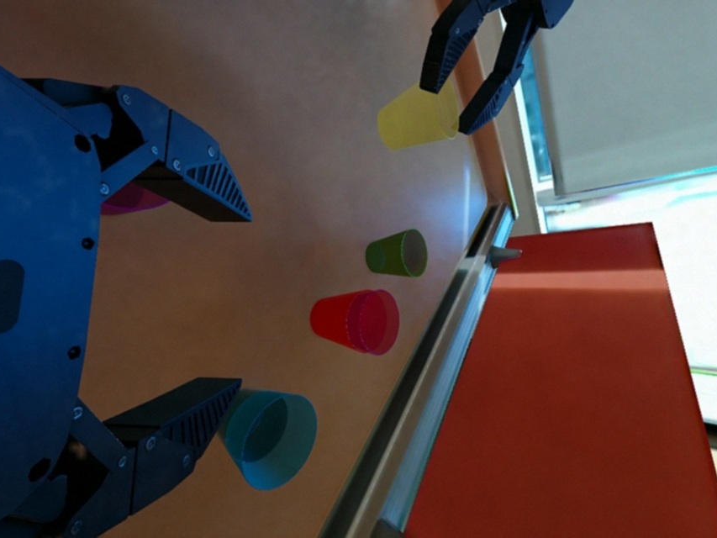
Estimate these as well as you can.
how far is the pink plastic cup near (377, 306) from the red plastic cup near (330, 328) in real life
Roughly is fine. Tell me briefly. Answer: About 7 centimeters.
How much further away from here is the green plastic cup near (412, 260) than the red plastic cup near (330, 328)? Roughly is fine. Tell me briefly. Answer: Estimated 14 centimeters.
Is distance camera to the yellow plastic cup near (429, 125) smaller than 10 centimeters? Write 1 for yes and 0 for no. Answer: 0
For the log: distance between the yellow plastic cup near (429, 125) and the blue plastic cup near (268, 455)? Roughly is fine. Answer in a sentence. Answer: The distance is about 39 centimeters.
